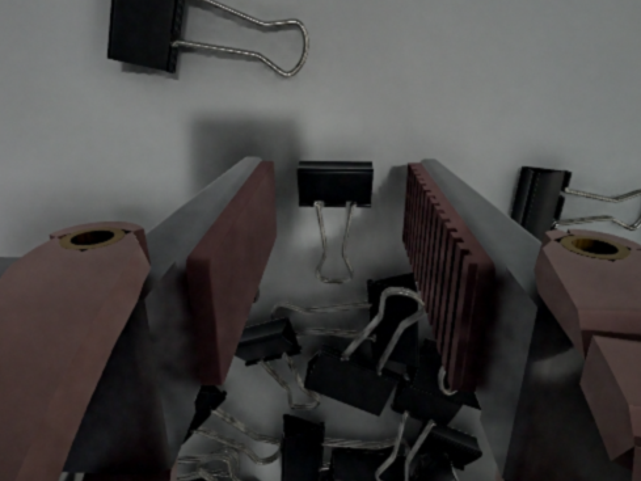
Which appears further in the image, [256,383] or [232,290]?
[256,383]

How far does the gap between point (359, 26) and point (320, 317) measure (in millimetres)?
80

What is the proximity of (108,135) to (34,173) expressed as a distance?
24 millimetres

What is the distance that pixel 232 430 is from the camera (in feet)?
0.511

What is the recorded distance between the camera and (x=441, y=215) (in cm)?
7.1

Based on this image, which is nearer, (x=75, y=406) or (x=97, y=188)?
(x=75, y=406)

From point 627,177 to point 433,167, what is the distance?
0.059 meters

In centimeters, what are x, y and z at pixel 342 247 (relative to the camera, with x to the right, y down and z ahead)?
(0.6, 0.2, 12.5)

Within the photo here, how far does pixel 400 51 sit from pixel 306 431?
114 millimetres

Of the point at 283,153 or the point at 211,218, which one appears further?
the point at 283,153

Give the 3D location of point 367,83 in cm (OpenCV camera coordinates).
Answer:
(1.2, -3.9, 11.2)

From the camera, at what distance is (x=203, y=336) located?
59 mm

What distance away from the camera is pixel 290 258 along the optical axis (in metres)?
0.131

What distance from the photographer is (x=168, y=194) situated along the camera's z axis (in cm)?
12.5

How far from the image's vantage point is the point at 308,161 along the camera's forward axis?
11.8 centimetres

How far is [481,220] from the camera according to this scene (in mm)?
66

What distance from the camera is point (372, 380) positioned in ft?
0.441

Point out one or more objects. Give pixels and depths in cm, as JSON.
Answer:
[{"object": "small black clip", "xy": [351, 178], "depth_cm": 11.3}, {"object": "medium black clip", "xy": [136, 45], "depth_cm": 10.3}]
